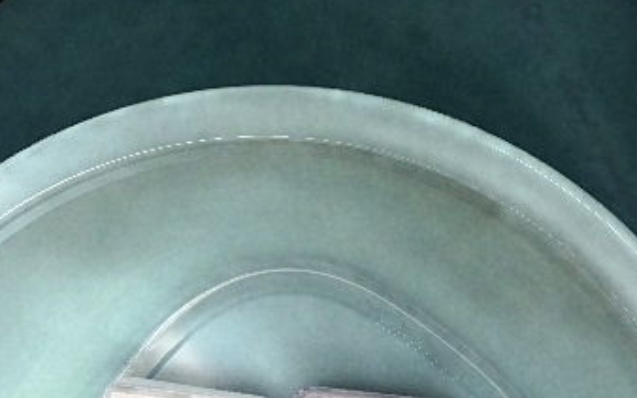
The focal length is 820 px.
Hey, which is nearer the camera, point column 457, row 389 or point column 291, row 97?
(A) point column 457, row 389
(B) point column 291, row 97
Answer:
B
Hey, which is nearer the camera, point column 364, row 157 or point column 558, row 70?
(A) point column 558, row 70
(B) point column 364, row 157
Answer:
B
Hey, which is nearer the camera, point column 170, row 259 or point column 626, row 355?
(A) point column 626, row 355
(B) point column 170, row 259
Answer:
A
